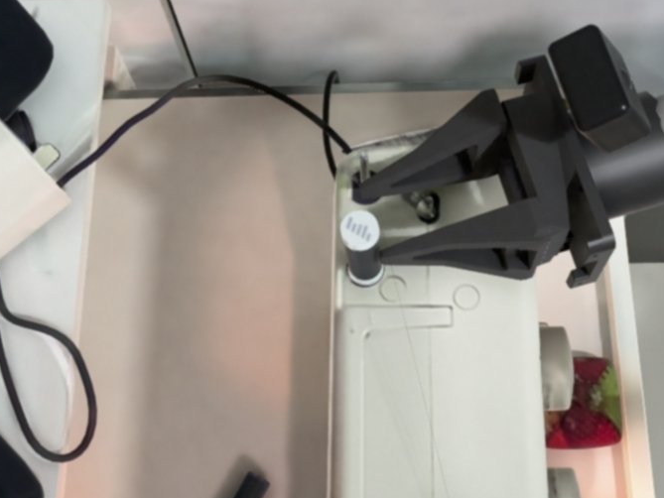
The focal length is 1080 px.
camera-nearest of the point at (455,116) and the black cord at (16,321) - The point at (455,116)
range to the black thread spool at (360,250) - 20 in
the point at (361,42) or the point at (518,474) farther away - The point at (361,42)
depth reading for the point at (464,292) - 22 in
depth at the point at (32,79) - 32 in
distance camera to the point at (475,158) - 21 in
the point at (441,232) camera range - 20 in
